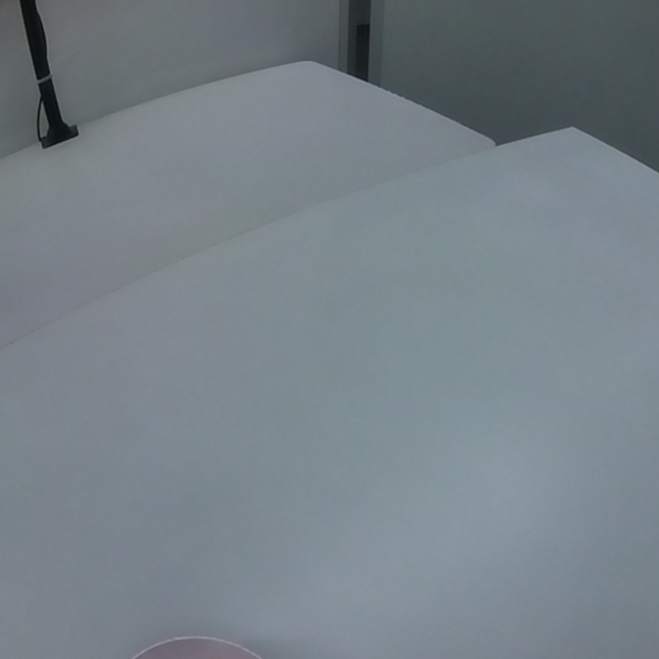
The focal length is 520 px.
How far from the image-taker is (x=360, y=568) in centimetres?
32.1

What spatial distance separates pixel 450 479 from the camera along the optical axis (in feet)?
1.198

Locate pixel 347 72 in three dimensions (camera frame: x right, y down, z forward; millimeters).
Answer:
(34, -695, 1298)

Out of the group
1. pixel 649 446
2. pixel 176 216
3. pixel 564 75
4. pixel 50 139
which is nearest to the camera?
pixel 649 446

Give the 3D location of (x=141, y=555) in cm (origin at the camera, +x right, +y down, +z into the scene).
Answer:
(-13.7, 15.6, 33.0)

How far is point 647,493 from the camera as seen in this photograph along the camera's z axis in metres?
0.341

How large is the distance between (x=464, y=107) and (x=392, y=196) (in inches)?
31.90

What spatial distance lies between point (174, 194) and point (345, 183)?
0.758ft

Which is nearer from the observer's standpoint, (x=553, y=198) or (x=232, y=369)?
(x=232, y=369)

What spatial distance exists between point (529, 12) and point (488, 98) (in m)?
0.264

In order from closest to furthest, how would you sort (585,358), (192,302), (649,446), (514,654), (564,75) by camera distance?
(514,654) < (649,446) < (585,358) < (192,302) < (564,75)

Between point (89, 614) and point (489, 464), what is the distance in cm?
31.5

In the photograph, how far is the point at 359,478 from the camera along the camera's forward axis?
370 millimetres

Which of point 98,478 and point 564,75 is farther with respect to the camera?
point 564,75

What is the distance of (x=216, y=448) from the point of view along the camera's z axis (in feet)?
1.290

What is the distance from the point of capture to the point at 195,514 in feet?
1.158

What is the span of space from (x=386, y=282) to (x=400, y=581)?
30.3 centimetres

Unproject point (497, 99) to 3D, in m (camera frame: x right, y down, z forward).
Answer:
(0.425, -0.614, 1.234)

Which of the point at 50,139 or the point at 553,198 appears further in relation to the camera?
the point at 50,139

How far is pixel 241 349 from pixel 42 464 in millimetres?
205

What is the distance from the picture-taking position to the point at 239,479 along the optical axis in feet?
1.223

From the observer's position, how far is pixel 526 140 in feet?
2.582

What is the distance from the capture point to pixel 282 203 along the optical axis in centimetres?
64.3
